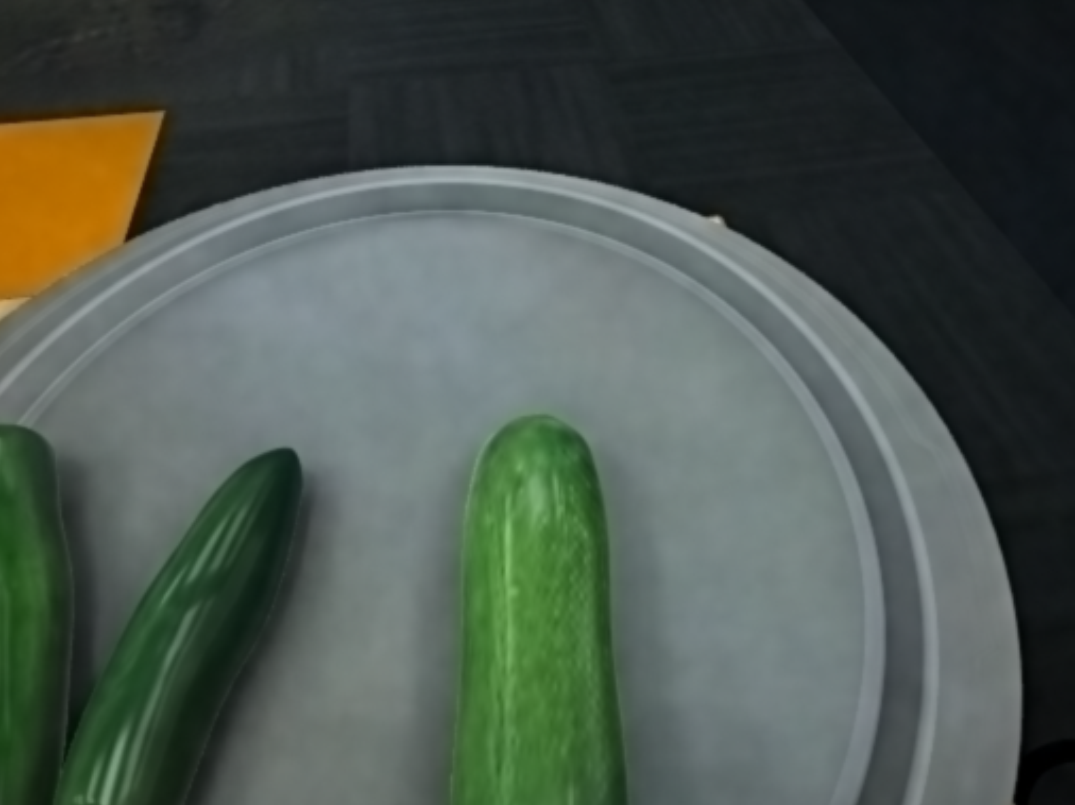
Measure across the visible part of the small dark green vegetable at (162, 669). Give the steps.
Real span: about 3.0 cm
Endpoints: (115, 648), (225, 697)
Apparent span = sqrt((225 - 115)^2 + (697 - 648)^2) = 120 px
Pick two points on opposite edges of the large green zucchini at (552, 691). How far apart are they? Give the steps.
Real span: about 3.7 cm
Endpoints: (459, 689), (617, 694)
Apparent span = sqrt((617 - 459)^2 + (694 - 689)^2) = 158 px
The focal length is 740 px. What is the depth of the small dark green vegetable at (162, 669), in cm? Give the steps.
Depth = focal length * real span / apparent span = 740 * 3.0 / 120 = 18.5 cm
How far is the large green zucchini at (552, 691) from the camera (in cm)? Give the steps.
Depth = focal length * real span / apparent span = 740 * 3.7 / 158 = 17.3 cm
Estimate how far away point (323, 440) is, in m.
0.255
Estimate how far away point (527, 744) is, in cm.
15.6
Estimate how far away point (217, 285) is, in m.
0.304
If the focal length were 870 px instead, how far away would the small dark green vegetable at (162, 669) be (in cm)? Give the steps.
Depth = focal length * real span / apparent span = 870 * 3.0 / 120 = 21.8 cm
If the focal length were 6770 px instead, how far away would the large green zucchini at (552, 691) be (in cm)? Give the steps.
Depth = focal length * real span / apparent span = 6770 * 3.7 / 158 = 158.5 cm
